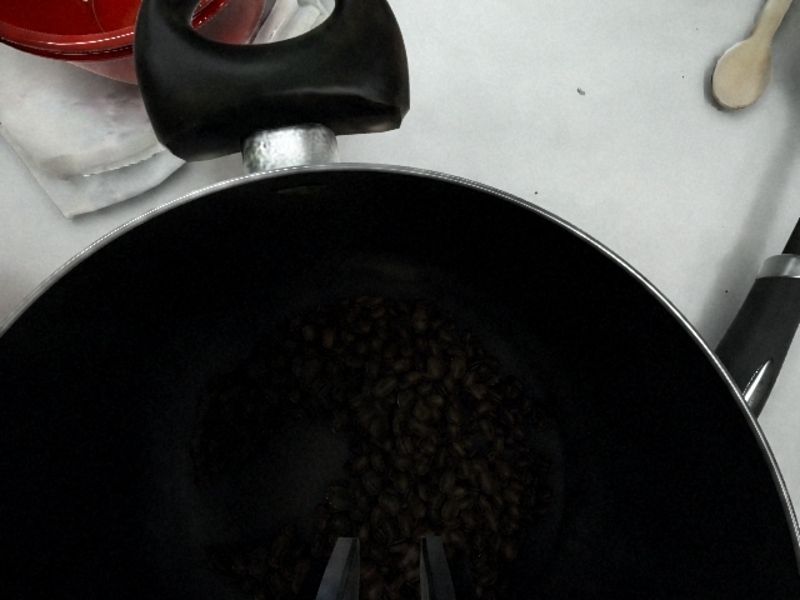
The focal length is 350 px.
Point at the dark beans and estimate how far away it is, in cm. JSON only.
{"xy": [400, 466], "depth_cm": 18.5}
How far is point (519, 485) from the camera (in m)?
0.185
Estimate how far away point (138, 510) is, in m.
0.170
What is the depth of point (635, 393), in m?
0.136
